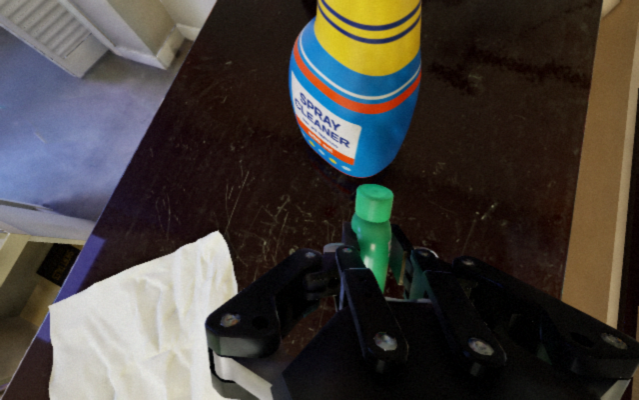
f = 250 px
Is it the case that the surface at 600,302 is closer to the camera than the spray bottle at pixel 373,73? Yes or no?
no

What's the depth to the surface at 382,243? (Unit: cm)
14.6cm

Which is the more distant of the surface at 193,314 and the surface at 348,136?
the surface at 193,314

Depth comparison between the surface at 220,98 and the surface at 314,300: which is farther?
the surface at 220,98

How far away from the viewer does the surface at 274,210 sit? (Unit: cm)
27.9cm

what is distance between the surface at 348,136 and the spray bottle at pixel 373,73
(Unit: cm)
5.5cm

